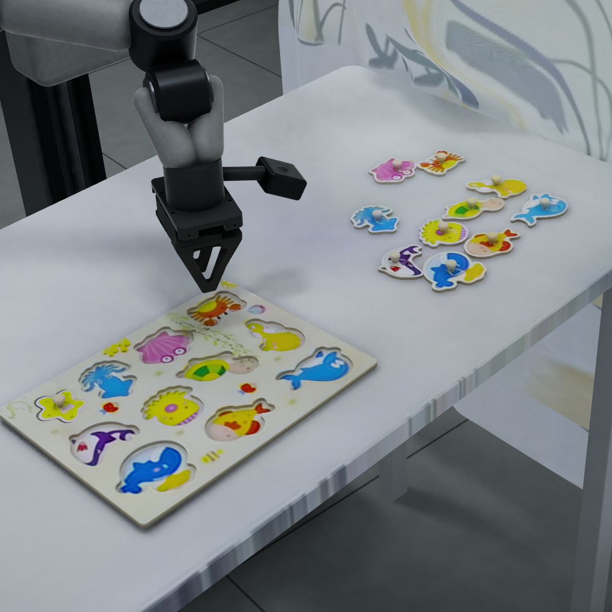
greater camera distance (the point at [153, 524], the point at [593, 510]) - The point at [593, 510].
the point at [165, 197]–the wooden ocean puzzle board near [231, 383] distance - 0.19 meters.
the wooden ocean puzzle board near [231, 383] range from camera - 1.19 meters.
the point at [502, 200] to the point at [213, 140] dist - 0.43 meters.
